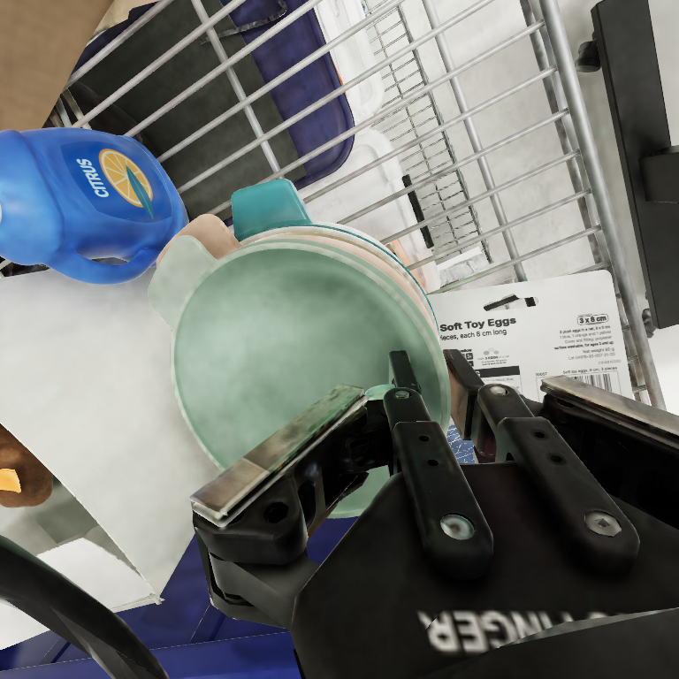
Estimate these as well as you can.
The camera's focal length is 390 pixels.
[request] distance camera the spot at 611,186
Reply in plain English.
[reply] Its depth is about 81.5 cm.
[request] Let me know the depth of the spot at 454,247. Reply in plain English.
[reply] Estimated at 21.8 cm.
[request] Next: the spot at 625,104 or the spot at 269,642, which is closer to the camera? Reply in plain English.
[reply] The spot at 269,642, I think.
